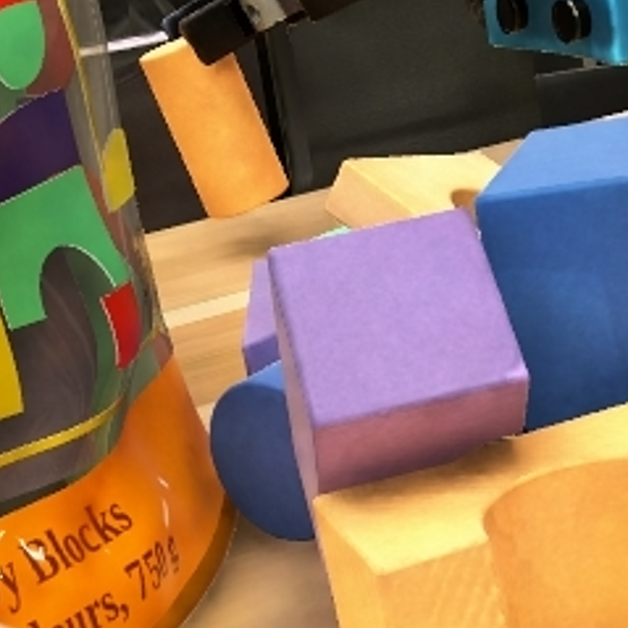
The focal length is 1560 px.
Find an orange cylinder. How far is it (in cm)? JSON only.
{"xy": [195, 109], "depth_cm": 65.3}
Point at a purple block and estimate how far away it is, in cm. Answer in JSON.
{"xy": [432, 311], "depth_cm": 26.5}
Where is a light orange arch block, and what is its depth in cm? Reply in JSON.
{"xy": [550, 566], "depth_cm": 26.6}
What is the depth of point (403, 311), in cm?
26.6
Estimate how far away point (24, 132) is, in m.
0.298
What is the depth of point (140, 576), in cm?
30.8
